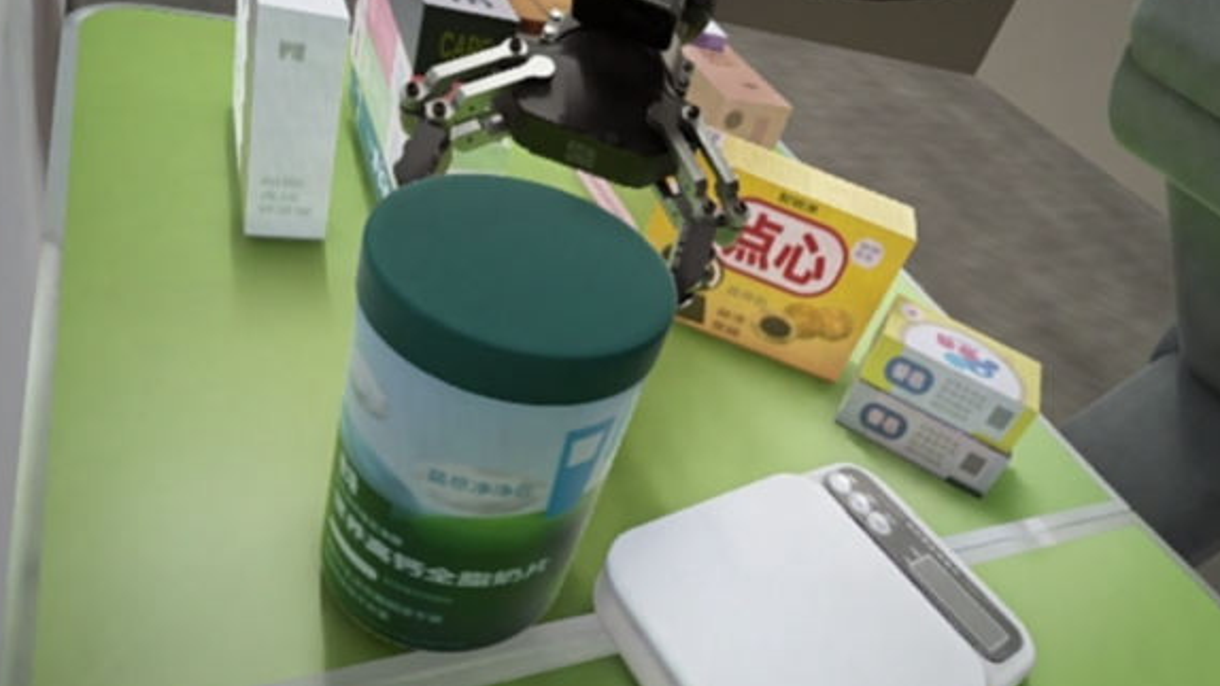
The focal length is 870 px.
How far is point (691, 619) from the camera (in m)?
0.347
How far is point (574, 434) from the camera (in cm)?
28.0
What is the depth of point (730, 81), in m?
0.647
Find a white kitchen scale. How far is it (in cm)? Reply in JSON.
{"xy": [785, 670], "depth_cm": 34.2}
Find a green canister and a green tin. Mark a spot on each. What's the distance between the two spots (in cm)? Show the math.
Green canister: at (579, 285), depth ≈ 28.5 cm
Green tin: at (413, 542), depth ≈ 29.9 cm
Gap across the image ≈ 10.5 cm
Depth gap = 29.9 − 28.5 = 1.4 cm
Straight-line distance = √(gap across the image² + depth gap²) = √(10.5² + 1.4²) = 10.6 cm
